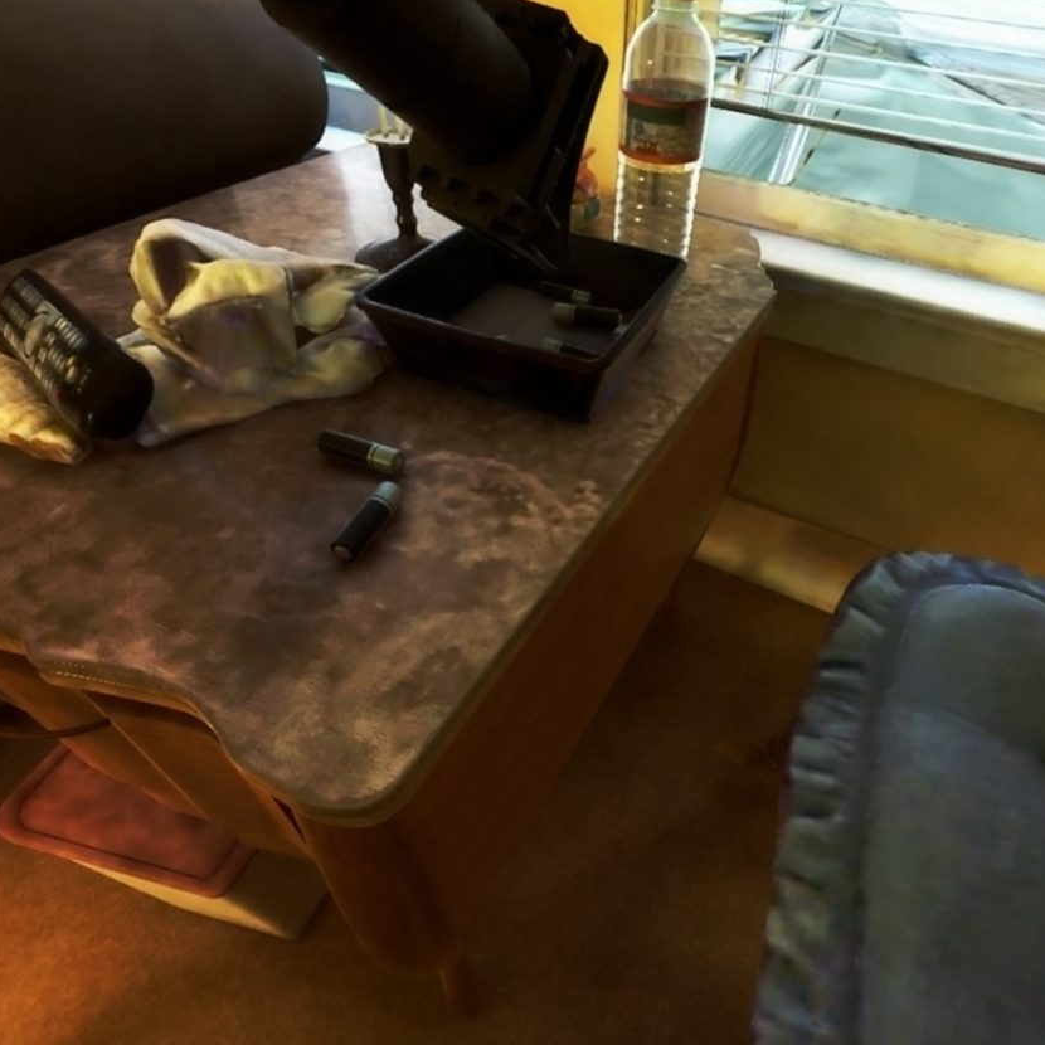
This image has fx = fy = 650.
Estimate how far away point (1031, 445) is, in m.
0.77
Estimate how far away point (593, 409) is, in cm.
41.5
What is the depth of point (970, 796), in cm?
37.7
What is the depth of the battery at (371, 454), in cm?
36.4
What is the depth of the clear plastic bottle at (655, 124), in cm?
47.1
